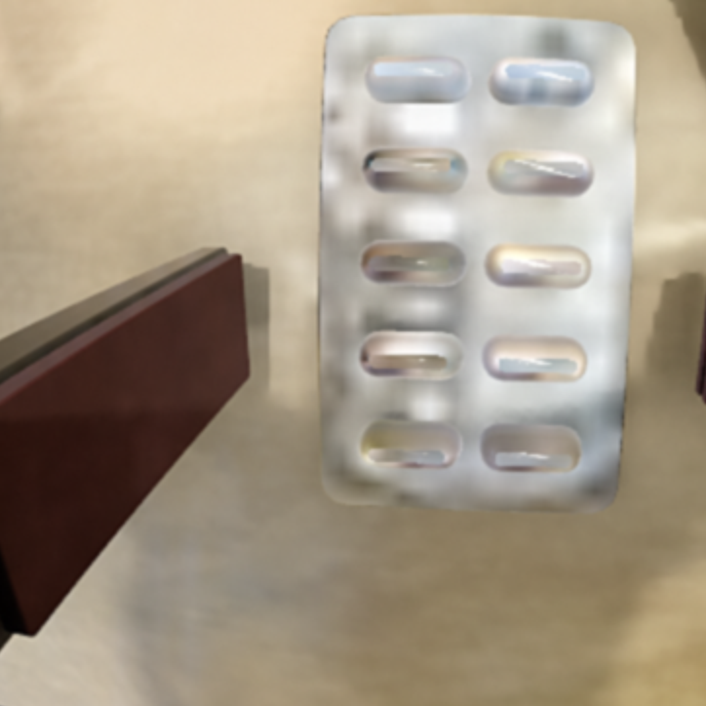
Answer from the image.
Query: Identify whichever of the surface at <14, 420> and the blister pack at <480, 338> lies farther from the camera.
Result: The blister pack at <480, 338>.
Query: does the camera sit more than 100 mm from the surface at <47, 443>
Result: No.
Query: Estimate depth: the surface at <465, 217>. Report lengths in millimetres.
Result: Approx. 129 mm.
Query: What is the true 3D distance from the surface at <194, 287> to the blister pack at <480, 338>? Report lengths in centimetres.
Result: Approx. 5.7 cm.
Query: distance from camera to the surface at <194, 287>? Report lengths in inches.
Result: Approx. 3.8 in.
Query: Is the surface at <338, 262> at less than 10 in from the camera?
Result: Yes.
